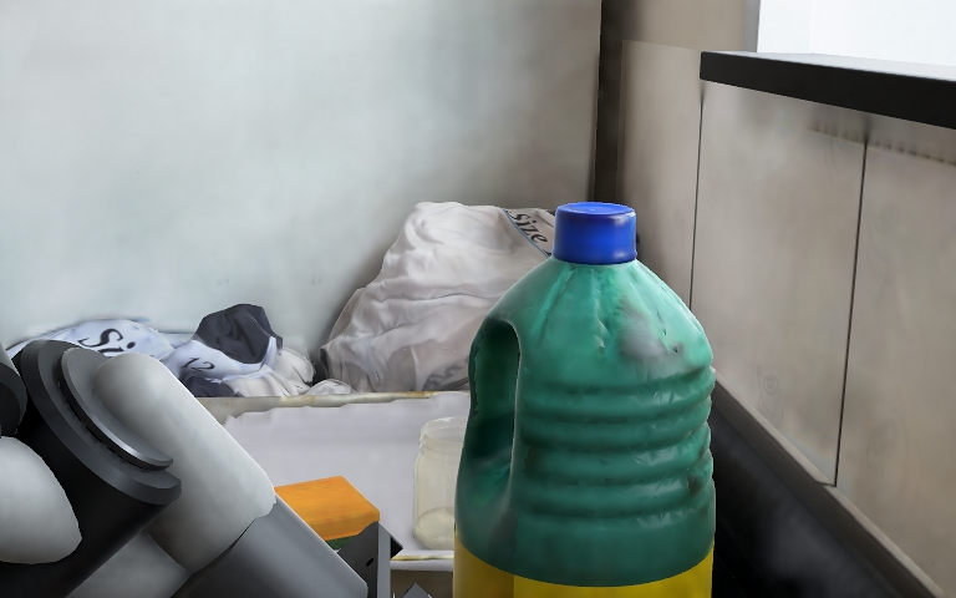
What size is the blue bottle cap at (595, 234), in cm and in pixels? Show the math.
Physical size ≈ 3.2 cm
Edge pixels: (554, 234), (634, 234)
Size in the image = 634 - 554 = 80 px
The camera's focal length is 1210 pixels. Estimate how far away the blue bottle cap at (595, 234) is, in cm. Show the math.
Distance from the camera = focal length * physical size / size in the image = 1210 * 3.2 / 80 = 48.4 cm
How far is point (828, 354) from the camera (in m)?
0.716
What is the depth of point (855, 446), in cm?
68.0
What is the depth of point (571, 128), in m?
1.178
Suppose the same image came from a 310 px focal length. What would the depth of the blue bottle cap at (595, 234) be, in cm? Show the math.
Distance from the camera = focal length * physical size / size in the image = 310 * 3.2 / 80 = 12.4 cm
